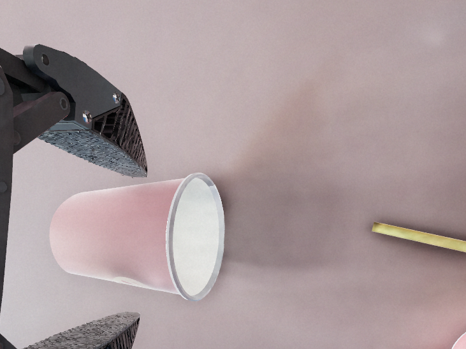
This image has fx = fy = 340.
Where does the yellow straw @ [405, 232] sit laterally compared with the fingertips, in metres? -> 0.154 metres right
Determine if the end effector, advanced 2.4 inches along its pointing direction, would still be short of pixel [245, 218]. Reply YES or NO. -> NO
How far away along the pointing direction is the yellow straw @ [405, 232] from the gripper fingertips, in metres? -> 0.015 metres
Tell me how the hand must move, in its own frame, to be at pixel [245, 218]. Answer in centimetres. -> 5.8 centimetres right, 1.7 centimetres up, 3.0 centimetres forward
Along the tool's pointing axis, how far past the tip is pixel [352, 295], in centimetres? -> 2.6 centimetres
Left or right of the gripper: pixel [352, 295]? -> right
